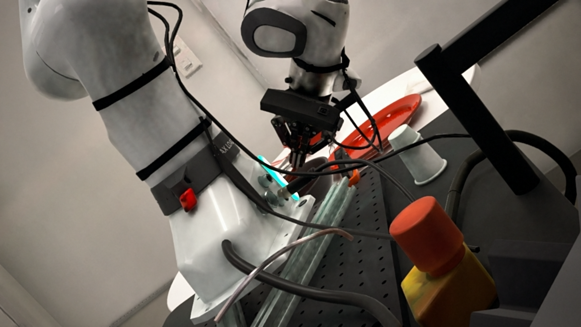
Prompt: At what distance from the camera does the cable at (x=528, y=140) appear? Spell it out.
Response: Six hundred seventy-three millimetres

Prompt: For the point at (x=113, y=202) and the point at (x=434, y=311), how much farther from the camera is the first? Spell it out.
Response: One thousand nine hundred twelve millimetres

Prompt: What's the range from the camera to the point at (x=294, y=50)? Spell it out.
Response: One thousand seventy-three millimetres

Prompt: When you look at this picture and think about how far things are from the camera, which would you say is nearer, the red cylinder at (x=437, y=246) or the point at (x=254, y=85)?
Response: The red cylinder at (x=437, y=246)

